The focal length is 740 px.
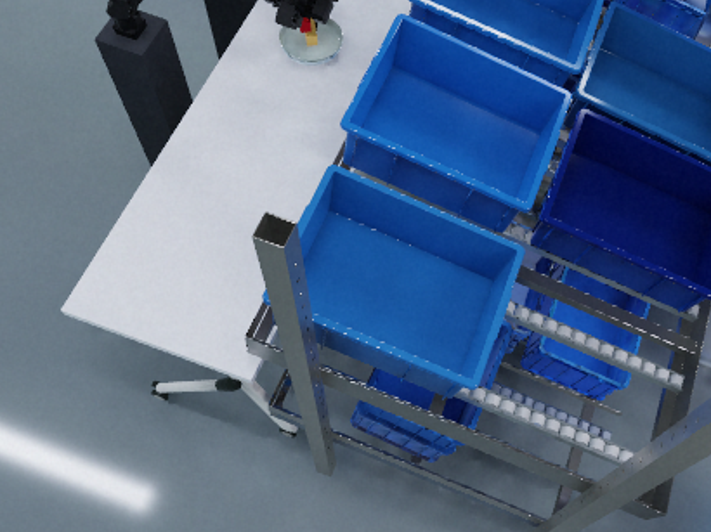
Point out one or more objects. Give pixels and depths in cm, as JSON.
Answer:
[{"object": "blue bin", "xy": [430, 115], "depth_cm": 196.6}, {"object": "dark blue crate", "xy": [602, 207], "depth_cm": 191.5}]

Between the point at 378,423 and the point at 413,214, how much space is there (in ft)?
1.997

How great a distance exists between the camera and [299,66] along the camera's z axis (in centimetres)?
221.6

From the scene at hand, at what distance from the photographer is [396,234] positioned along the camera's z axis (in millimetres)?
1782

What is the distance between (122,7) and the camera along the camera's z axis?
2011mm

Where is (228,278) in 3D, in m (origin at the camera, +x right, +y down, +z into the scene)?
(-0.315, 0.032, 1.890)

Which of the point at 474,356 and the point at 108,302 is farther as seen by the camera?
the point at 108,302

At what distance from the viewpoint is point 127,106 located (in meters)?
2.343

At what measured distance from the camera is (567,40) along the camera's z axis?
214.0cm

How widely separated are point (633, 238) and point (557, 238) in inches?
10.30

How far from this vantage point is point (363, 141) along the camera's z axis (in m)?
1.757

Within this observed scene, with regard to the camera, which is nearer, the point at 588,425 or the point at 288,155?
the point at 288,155

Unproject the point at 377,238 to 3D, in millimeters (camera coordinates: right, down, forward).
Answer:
(53, -66, 1793)

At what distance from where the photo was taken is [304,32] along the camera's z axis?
2164mm

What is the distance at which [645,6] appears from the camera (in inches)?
96.09

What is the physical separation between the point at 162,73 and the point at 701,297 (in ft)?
5.186

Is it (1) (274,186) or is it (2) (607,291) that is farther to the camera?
(2) (607,291)

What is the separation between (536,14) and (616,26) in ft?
0.764
